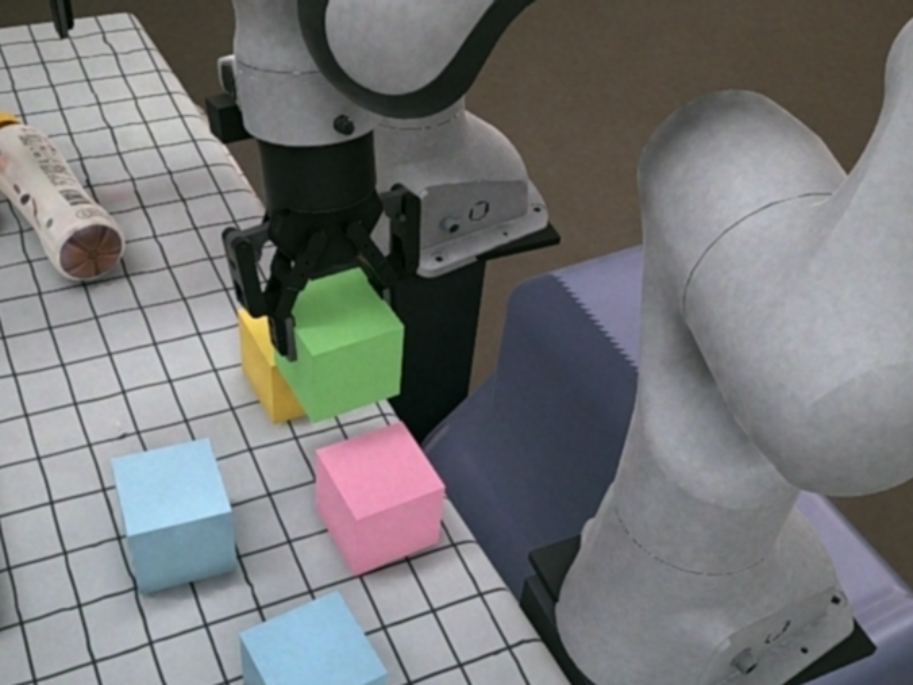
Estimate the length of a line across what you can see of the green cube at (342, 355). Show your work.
Real size ≈ 9.7 cm
Edges: (316, 279), (360, 406)
Size in pixels = √((360 - 316)² + (406 - 279)²) = 134 px
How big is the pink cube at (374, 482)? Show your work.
Real size ≈ 9.7 cm
Edges: (356, 436), (404, 556)
Size in pixels = √((404 - 356)² + (556 - 436)²) = 129 px
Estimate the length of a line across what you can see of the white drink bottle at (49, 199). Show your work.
Real size ≈ 5.7 cm
Edges: (25, 218), (76, 180)
Size in pixels = √((76 - 25)² + (218 - 180)²) = 64 px
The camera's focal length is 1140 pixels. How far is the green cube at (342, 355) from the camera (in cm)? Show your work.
Distance from the camera = focal length × real size / size in pixels = 1140 × 9.7 / 134 = 82.5 cm
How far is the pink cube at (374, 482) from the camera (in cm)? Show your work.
Distance from the camera = focal length × real size / size in pixels = 1140 × 9.7 / 129 = 85.7 cm
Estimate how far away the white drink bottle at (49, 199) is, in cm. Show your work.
Distance from the camera = focal length × real size / size in pixels = 1140 × 5.7 / 64 = 101.5 cm
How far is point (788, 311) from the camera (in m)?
0.519
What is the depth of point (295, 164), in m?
0.706
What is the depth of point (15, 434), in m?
0.895
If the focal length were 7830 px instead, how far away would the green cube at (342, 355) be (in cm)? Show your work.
Distance from the camera = focal length × real size / size in pixels = 7830 × 9.7 / 134 = 566.8 cm
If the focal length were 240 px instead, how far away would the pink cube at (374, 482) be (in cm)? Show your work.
Distance from the camera = focal length × real size / size in pixels = 240 × 9.7 / 129 = 18.0 cm
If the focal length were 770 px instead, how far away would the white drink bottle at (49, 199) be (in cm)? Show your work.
Distance from the camera = focal length × real size / size in pixels = 770 × 5.7 / 64 = 68.6 cm
